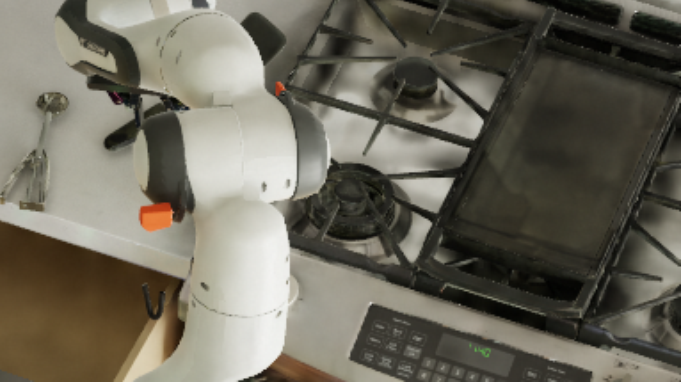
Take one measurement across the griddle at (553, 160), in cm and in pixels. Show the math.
Real size ≈ 22.0 cm
Edges: (485, 129), (636, 198)
Apparent size = √((636 − 485)² + (198 − 129)²) = 166 px
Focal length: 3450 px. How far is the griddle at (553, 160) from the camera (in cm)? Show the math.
Depth = focal length × real size ÷ apparent size = 3450 × 22.0 ÷ 166 = 457.2 cm
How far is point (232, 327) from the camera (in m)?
3.794
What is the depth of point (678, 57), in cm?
459.9
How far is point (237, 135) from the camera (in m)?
3.786
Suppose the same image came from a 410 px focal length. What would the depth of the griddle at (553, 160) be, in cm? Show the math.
Depth = focal length × real size ÷ apparent size = 410 × 22.0 ÷ 166 = 54.3 cm
